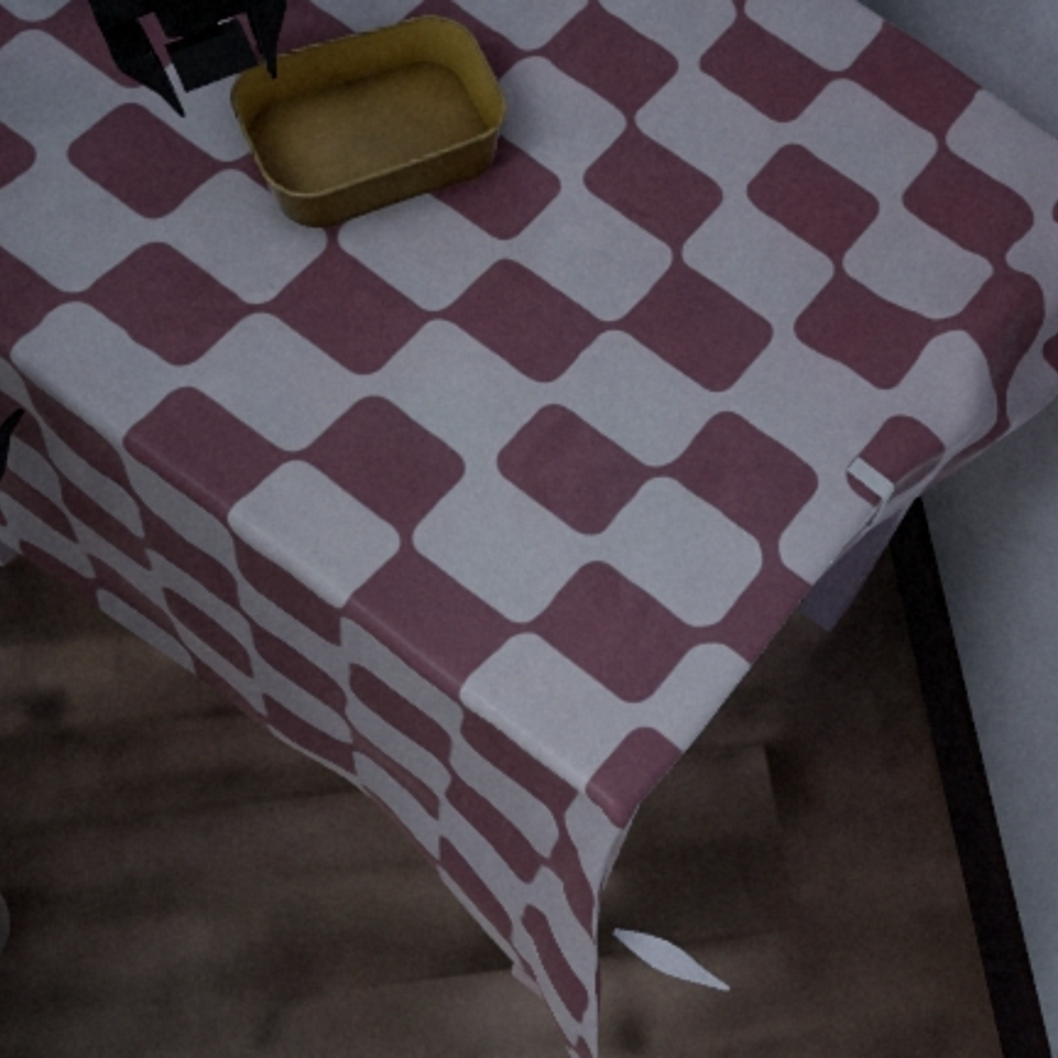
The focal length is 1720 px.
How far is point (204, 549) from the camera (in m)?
1.118
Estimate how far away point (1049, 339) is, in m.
1.236
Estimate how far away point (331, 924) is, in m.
1.706
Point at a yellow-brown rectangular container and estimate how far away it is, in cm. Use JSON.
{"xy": [444, 94], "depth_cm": 119.2}
